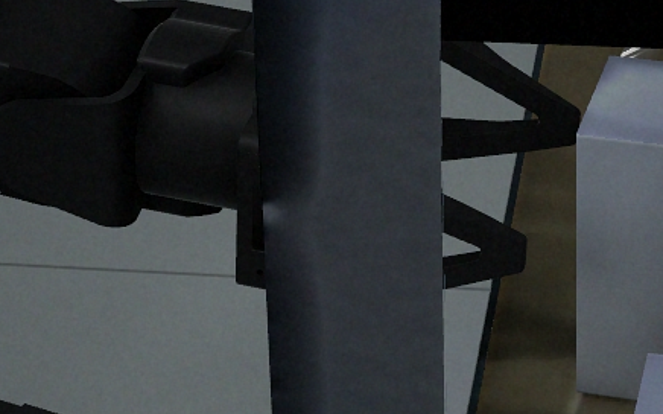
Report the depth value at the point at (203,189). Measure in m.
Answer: Maybe 1.31 m.
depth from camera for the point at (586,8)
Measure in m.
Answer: The point at (586,8) sits about 0.77 m away.
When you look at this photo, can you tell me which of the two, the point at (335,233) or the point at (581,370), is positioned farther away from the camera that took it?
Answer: The point at (581,370).
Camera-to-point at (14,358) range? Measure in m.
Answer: The camera is 2.31 m from the point at (14,358).
